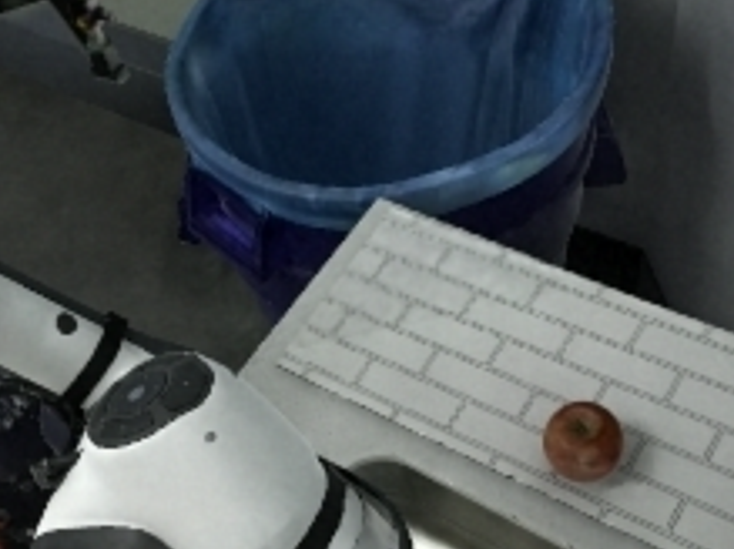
more distant: the red apple at pixel (588, 436) or pixel (434, 242): pixel (434, 242)
dist pixel (625, 286) to pixel (447, 11) (centimeters): 71.1
depth reading for pixel (625, 286) (centimeters): 206.5
